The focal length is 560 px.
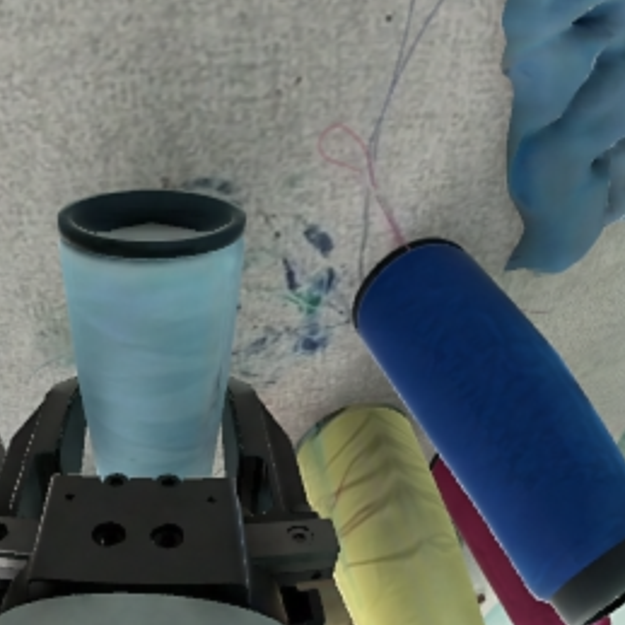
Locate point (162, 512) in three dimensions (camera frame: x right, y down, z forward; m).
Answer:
(-0.025, 0.037, 0.094)

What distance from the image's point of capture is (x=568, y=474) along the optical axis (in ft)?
0.51

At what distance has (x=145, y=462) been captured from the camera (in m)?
0.15

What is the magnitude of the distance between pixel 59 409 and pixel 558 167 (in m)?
0.22

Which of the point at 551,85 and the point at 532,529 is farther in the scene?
the point at 551,85

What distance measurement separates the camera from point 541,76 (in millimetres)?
200

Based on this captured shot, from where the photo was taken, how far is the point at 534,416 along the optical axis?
17.3 centimetres

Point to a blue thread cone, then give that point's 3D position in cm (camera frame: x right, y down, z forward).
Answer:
(536, 476), at (7.1, 5.2, 16.1)

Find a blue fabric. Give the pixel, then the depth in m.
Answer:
(590, 20), 0.200 m

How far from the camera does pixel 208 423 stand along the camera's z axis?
0.521ft

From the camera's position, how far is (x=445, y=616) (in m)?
0.21

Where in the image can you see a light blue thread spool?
(158, 413)

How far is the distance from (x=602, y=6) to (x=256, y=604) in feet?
0.81

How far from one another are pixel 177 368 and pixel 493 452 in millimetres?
106

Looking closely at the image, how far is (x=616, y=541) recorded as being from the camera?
14.1 cm

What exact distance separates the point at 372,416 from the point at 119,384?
0.18 metres

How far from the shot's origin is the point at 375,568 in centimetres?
23.3

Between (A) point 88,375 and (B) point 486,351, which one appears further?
(B) point 486,351

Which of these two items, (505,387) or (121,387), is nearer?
(121,387)

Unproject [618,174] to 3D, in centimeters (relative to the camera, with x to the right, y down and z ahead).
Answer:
(15.7, -5.8, 24.8)
